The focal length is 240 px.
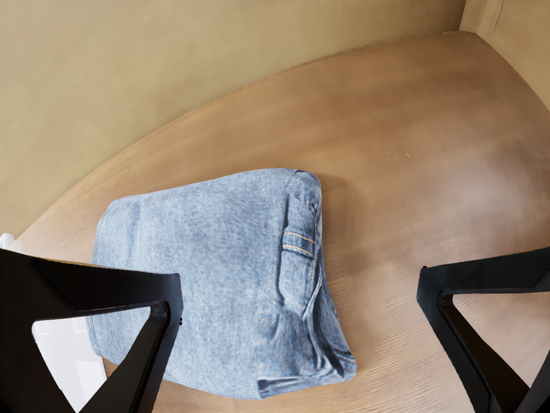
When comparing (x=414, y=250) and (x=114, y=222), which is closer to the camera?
(x=414, y=250)

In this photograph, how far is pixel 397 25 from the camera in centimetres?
23.3

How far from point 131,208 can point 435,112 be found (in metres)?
0.323

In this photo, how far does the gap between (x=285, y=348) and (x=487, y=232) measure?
19.2 cm

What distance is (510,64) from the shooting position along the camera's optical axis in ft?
0.639

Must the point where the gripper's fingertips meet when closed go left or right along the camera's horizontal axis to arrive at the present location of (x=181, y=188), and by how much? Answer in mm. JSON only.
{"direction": "left", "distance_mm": 93}

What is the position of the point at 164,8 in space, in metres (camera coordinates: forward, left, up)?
(0.159, 0.105, 0.187)

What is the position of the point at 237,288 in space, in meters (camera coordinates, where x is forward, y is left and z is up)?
(0.154, 0.025, -0.054)

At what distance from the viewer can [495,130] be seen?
0.588 feet

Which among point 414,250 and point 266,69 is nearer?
point 414,250

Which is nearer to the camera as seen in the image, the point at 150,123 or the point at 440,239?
the point at 440,239

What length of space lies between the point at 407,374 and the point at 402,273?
84 millimetres

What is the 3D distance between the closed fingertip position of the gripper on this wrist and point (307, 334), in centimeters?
7.2

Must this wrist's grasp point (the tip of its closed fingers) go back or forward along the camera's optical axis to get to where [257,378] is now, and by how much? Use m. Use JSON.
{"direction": "forward", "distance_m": 0.049}

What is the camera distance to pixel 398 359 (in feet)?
0.478

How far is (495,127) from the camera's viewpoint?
7.09 inches

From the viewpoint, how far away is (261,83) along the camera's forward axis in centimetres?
27.7

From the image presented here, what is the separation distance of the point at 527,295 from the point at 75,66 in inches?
19.55

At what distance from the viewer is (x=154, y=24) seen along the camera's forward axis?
171mm

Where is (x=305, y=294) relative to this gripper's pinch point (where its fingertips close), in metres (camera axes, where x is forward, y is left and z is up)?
(0.058, -0.007, -0.022)

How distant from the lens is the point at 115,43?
16.9cm

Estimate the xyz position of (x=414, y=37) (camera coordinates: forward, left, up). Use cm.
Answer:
(24.9, -19.9, 24.1)

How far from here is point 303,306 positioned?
137 millimetres

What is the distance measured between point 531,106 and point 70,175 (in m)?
0.686

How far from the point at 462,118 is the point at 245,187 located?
0.779ft
